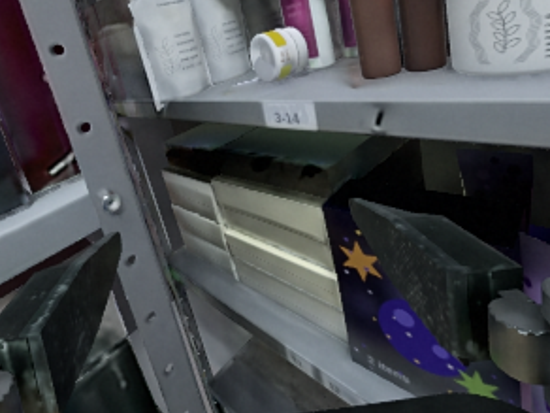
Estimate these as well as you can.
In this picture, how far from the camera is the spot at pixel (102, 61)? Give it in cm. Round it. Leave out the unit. 54
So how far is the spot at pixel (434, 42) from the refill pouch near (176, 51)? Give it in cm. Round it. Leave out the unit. 30
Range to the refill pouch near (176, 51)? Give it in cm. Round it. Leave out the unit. 42
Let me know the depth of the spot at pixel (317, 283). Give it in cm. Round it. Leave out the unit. 53
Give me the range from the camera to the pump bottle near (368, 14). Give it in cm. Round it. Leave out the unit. 29
